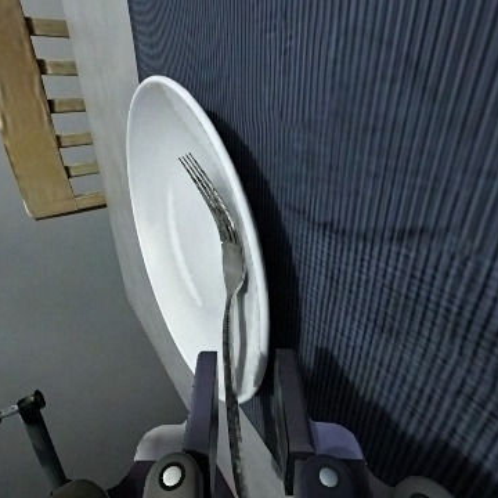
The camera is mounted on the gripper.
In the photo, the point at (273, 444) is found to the right of the gripper.
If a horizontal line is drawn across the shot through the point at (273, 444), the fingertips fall above it.
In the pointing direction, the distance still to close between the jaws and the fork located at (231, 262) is 0.06 meters.
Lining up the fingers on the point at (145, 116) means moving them 0.06 meters left and 0.08 meters up.
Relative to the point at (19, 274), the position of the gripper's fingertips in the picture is lower.
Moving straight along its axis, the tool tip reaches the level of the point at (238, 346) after 0.06 meters.
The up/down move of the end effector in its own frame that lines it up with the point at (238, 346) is 0.04 meters down.
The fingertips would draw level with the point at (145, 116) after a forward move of 0.13 meters.
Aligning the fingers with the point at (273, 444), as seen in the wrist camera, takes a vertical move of 0.11 meters down.
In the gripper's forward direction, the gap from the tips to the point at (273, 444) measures 0.05 meters.
